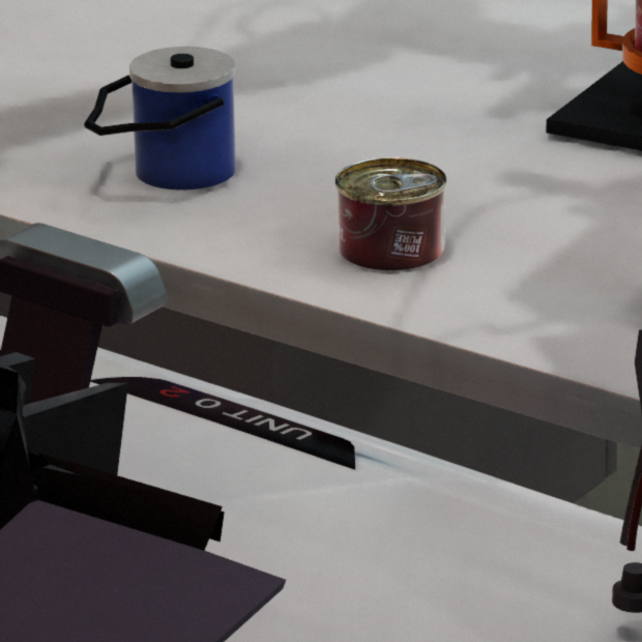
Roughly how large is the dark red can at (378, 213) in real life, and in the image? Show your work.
True size: about 5.2 cm
Endpoints: (337, 213), (444, 213)
Size in pixels = 444 - 337 = 107 px
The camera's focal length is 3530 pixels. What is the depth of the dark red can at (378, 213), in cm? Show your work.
Depth = focal length * true size / size in pixels = 3530 * 5.2 / 107 = 171.6 cm
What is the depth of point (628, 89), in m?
1.918
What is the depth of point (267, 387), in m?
2.565
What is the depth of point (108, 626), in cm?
131.7
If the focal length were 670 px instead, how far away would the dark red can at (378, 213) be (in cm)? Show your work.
Depth = focal length * true size / size in pixels = 670 * 5.2 / 107 = 32.6 cm
